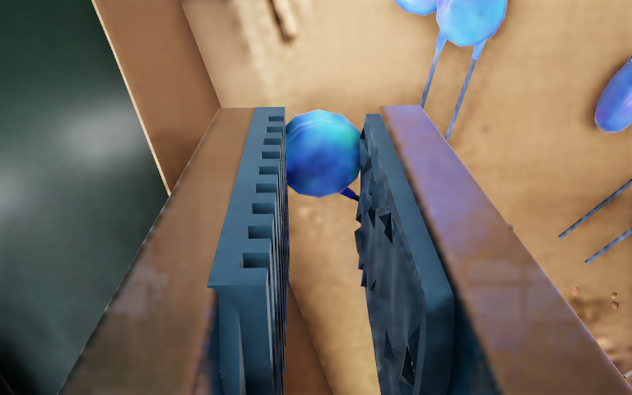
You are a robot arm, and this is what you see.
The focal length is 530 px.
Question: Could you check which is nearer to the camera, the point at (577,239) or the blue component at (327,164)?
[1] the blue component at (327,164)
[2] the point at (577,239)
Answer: [1] the blue component at (327,164)

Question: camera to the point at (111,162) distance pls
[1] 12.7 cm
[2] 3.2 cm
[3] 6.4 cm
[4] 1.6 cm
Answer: [1] 12.7 cm

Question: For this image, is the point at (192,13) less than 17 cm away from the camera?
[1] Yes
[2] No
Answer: [1] Yes

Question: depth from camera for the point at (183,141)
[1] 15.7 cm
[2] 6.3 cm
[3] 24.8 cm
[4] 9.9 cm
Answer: [4] 9.9 cm

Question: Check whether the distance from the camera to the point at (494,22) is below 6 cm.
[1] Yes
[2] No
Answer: [2] No

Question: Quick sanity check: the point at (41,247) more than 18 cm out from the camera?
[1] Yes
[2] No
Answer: [2] No

